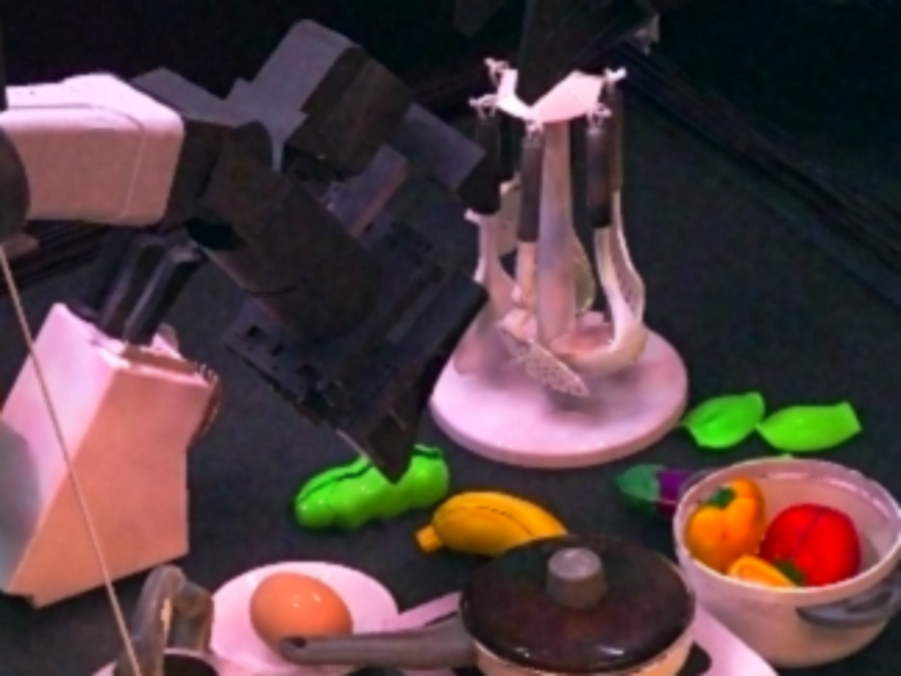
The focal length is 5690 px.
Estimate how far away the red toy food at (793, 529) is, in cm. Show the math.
Physical size ~ 3.7 cm
Edges: (782, 572), (801, 503)
Size in the image = sqrt((801 - 782)**2 + (572 - 503)**2) = 72 px
Depth = focal length * physical size / size in the image = 5690 * 3.7 / 72 = 292.4 cm
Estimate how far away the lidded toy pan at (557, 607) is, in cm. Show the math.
Physical size ~ 11.5 cm
Edges: (459, 607), (694, 607)
Size in the image = 694 - 459 = 235 px
Depth = focal length * physical size / size in the image = 5690 * 11.5 / 235 = 278.4 cm
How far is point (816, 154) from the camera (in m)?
3.236
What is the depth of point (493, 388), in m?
3.065
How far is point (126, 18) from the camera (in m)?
3.173
